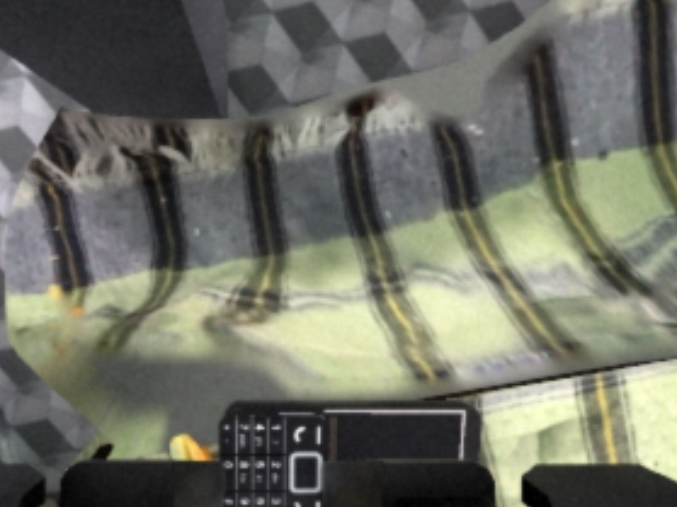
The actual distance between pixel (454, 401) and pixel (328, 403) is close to 2.4 inches.
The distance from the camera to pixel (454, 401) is 9.3 inches.
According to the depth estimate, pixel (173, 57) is 13.7 inches from the camera.
